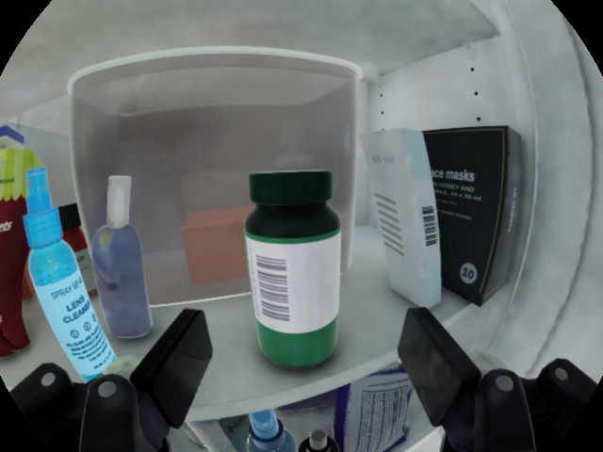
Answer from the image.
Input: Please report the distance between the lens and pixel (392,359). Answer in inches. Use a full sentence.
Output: The distance between the lens and pixel (392,359) is 5.1 inches.
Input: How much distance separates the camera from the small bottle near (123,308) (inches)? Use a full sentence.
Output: The estimated depth of the small bottle near (123,308) from the camera is 4.6 inches.
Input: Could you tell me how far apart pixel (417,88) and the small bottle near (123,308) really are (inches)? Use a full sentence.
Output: The straight-line distance between pixel (417,88) and the small bottle near (123,308) is 16.2 inches.
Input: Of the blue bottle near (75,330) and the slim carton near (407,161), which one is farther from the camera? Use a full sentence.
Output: Of the slim carton near (407,161) and the blue bottle near (75,330), the one with the larger depth is the slim carton.
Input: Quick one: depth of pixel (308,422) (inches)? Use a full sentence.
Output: Along the camera's viewing axis, pixel (308,422) is 10.6 inches out.
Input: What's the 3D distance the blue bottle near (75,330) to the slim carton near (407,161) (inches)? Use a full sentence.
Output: The direct distance between the blue bottle near (75,330) and the slim carton near (407,161) works out to 8.3 inches.
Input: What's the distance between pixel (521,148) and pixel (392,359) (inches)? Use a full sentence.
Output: Measured point to point, pixel (521,148) and pixel (392,359) are 8.5 inches apart.
